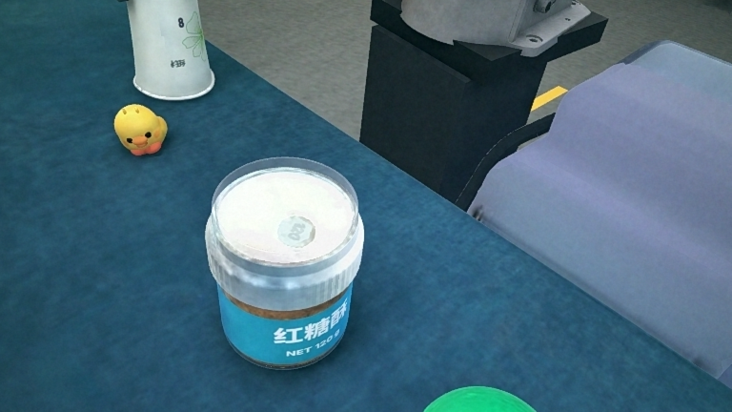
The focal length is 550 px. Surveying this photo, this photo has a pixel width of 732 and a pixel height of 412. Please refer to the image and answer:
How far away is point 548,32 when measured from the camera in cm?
56.0

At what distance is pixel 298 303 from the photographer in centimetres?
23.9

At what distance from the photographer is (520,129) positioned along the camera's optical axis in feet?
1.810

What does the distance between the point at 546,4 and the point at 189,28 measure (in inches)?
13.11

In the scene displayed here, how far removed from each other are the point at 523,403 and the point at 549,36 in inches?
17.03

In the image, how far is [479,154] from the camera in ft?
2.080

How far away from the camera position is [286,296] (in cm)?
23.4

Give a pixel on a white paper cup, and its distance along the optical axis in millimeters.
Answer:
(164, 61), 433 millimeters

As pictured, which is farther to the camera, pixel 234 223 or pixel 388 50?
pixel 388 50

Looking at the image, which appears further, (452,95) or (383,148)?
(383,148)

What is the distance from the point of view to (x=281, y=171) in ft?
0.897

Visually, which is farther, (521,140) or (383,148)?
(383,148)

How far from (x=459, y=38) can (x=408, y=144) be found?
0.462 feet

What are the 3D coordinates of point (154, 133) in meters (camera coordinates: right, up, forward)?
(-0.151, 0.052, 0.395)

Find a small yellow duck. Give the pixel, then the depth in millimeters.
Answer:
(132, 133), 385 millimeters

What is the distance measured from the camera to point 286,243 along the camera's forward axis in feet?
0.780

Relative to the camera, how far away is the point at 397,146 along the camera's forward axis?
64.7 centimetres

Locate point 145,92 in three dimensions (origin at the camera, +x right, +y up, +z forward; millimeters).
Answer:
(-181, 94, 454)

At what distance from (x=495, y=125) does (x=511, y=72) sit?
0.275 feet
